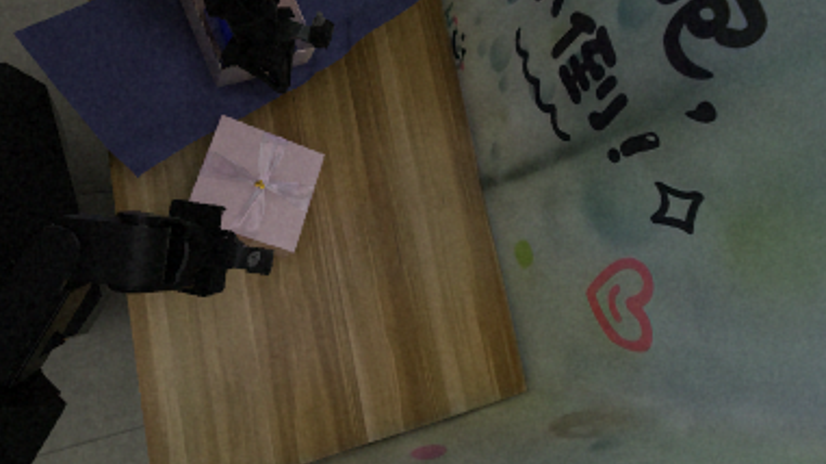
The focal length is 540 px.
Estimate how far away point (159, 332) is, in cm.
73.2
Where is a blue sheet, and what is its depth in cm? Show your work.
Location: (144, 98)
Edges: (92, 0), (205, 135)
Span in the image = sqrt((205 - 92)**2 + (135 - 0)**2) = 176 px
Real span ~ 26.2 cm
Depth = focal length * real span / span in the image = 540 * 26.2 / 176 = 80.4 cm
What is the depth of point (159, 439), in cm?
70.6
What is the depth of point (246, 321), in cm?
78.0
